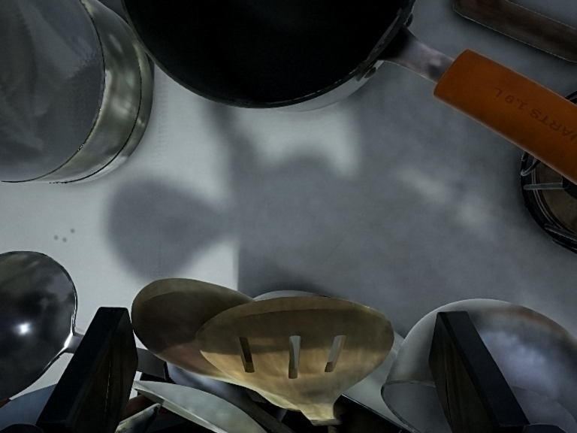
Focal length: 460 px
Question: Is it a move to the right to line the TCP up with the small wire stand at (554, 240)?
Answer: yes

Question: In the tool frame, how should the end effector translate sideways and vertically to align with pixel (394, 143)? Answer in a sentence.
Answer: Move the gripper 81 mm right and 27 mm down.

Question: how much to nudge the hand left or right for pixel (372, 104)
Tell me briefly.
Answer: Around 65 mm right.

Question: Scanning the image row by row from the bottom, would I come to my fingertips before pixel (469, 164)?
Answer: Yes.

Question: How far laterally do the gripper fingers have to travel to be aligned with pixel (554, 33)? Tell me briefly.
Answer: 181 mm right, more or less.

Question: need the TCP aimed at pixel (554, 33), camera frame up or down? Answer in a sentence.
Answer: That's a move up.

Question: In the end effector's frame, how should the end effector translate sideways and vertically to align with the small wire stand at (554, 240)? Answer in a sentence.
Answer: It's 184 mm right and 75 mm down.

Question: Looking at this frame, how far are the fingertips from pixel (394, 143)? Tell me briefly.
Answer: approx 237 mm

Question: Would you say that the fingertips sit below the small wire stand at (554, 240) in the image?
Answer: Yes.

